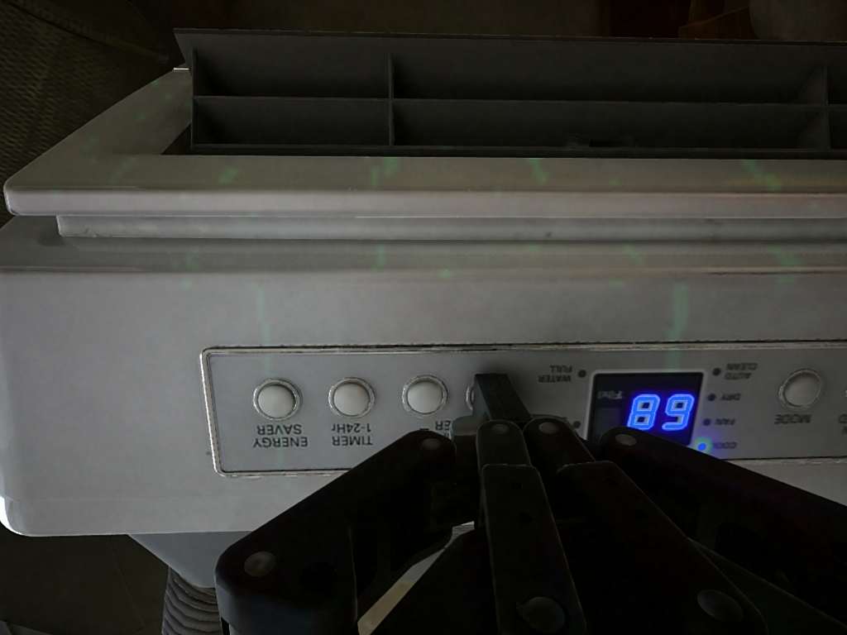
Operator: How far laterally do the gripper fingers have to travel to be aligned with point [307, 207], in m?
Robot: 0.061 metres to the left
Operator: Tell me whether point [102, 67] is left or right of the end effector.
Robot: left
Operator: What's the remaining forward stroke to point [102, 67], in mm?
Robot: around 155 millimetres
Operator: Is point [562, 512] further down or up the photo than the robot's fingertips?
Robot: down
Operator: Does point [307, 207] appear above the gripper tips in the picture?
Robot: yes
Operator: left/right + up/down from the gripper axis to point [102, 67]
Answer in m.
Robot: 0.195 metres to the left, 0.134 metres up
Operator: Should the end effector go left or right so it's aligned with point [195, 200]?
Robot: left
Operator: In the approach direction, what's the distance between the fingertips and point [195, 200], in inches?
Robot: around 0.5 inches
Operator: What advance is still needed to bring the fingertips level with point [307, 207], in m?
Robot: around 0.011 metres
